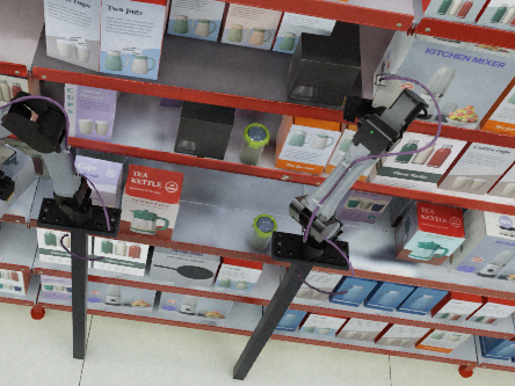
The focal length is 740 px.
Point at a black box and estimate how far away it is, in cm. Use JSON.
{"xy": [311, 81], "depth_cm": 182.5}
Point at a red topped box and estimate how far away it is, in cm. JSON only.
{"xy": [427, 242], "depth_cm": 229.0}
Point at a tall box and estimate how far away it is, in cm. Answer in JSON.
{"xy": [82, 41], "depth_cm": 177.8}
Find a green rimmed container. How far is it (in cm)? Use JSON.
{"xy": [256, 143], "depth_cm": 202.4}
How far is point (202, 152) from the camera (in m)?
2.105
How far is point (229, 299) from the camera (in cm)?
260.0
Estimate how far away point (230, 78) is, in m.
1.905
